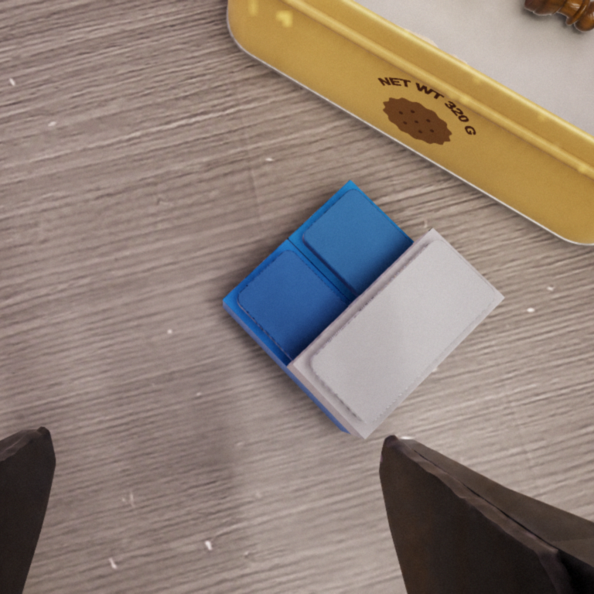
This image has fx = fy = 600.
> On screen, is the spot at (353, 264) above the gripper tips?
yes
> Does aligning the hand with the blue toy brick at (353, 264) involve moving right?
yes
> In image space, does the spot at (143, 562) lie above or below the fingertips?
below
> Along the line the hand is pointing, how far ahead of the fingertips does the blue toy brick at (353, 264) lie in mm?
84mm
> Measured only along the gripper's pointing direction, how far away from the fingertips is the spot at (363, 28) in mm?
121mm
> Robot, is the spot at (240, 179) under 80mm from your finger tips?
no
